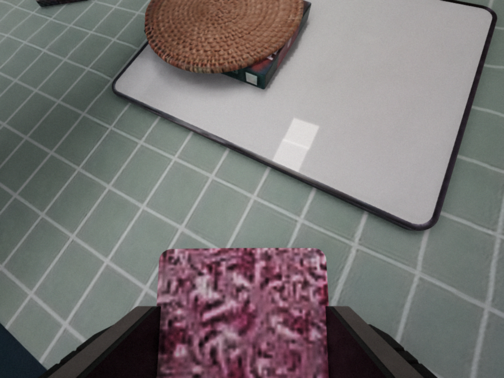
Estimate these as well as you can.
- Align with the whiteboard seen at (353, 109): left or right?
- Right.
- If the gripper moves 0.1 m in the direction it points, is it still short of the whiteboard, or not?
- No.
